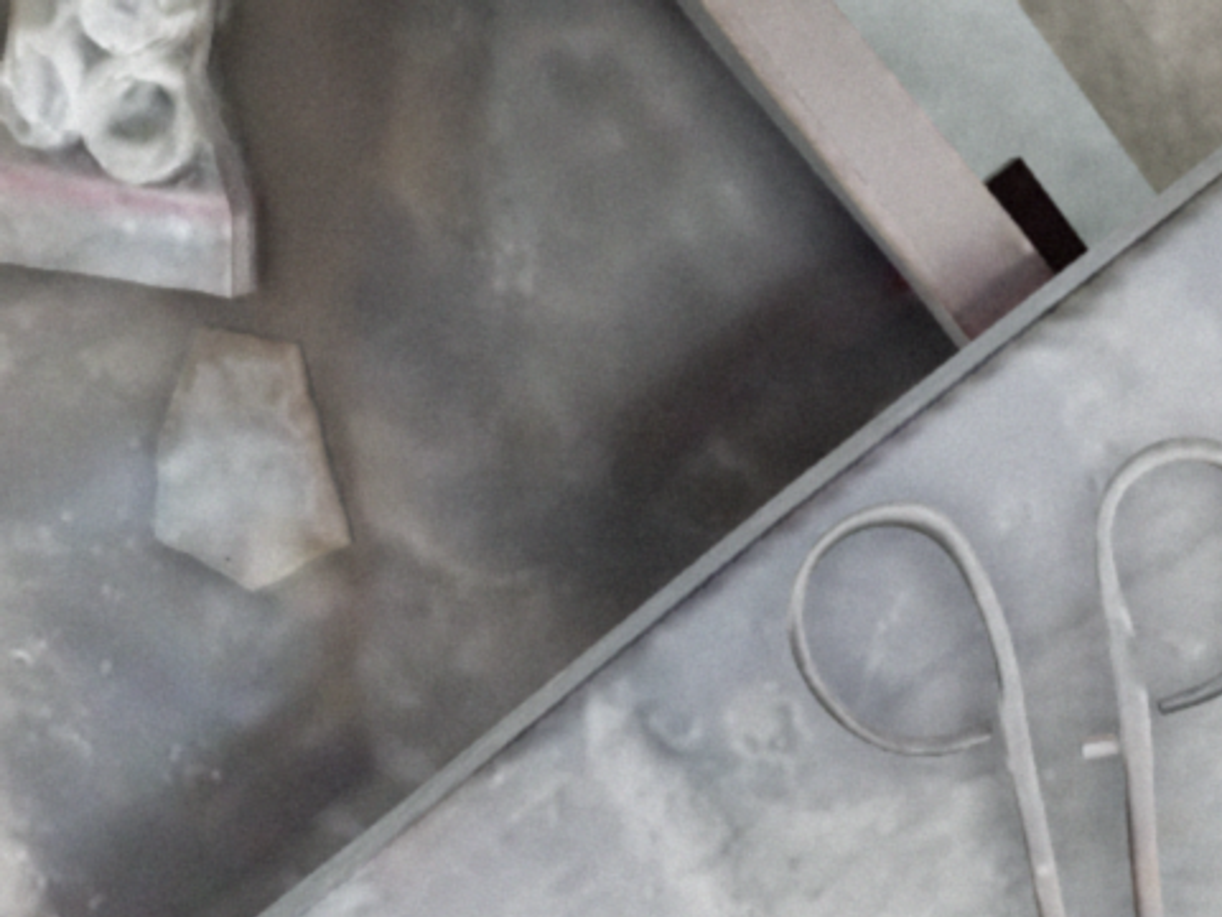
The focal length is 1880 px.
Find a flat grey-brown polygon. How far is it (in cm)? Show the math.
Location: (220, 459)
Edge pixels: (198, 328), (269, 585)
Apparent size = sqrt((269 - 198)**2 + (585 - 328)**2) = 267 px
Physical size ~ 5.1 cm
Distance from the camera = focal length * physical size / apparent size = 1880 * 5.1 / 267 = 35.9 cm
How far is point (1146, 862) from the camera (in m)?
0.266
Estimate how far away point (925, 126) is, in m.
0.290
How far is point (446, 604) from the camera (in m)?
0.373
